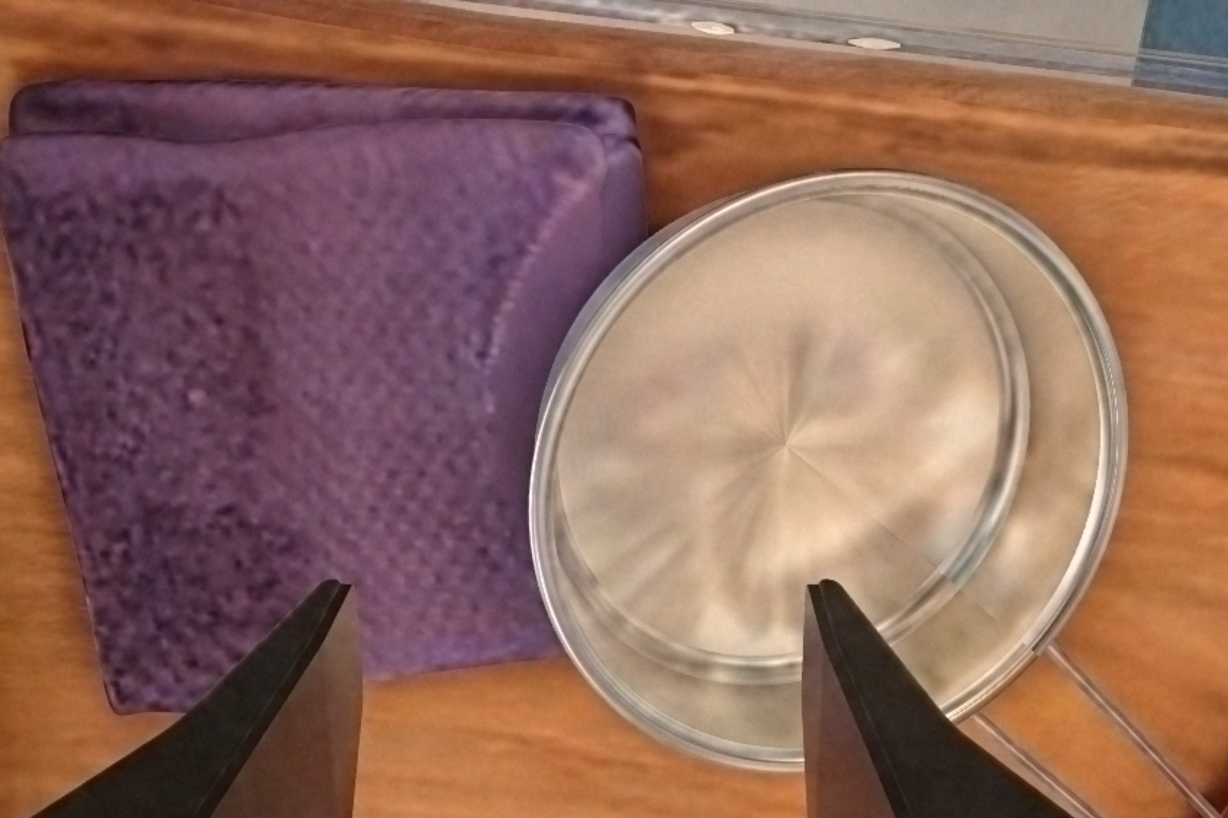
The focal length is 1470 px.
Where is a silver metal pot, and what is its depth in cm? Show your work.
Pixel: (766, 399)
Opposite edges: (561, 643), (1120, 502)
Size in the image = sqrt((1120 - 561)^2 + (643 - 502)^2) = 577 px
True size ≈ 9.5 cm
Distance from the camera = focal length * true size / size in the image = 1470 * 9.5 / 577 = 24.2 cm
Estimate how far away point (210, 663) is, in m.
0.27
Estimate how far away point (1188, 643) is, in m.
0.28
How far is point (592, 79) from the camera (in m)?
0.24
